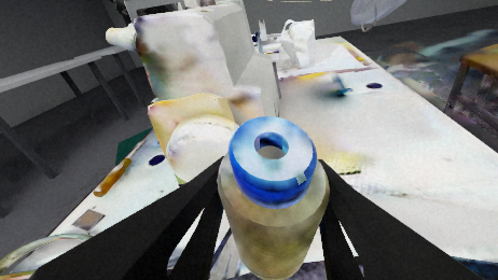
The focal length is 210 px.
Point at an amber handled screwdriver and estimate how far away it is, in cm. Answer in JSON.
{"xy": [99, 190], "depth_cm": 29.0}
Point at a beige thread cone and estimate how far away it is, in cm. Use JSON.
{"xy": [290, 196], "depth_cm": 7.0}
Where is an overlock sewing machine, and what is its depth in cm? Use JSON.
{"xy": [185, 63], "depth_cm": 23.0}
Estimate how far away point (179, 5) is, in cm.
34.8
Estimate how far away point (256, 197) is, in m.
0.073
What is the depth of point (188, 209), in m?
0.066
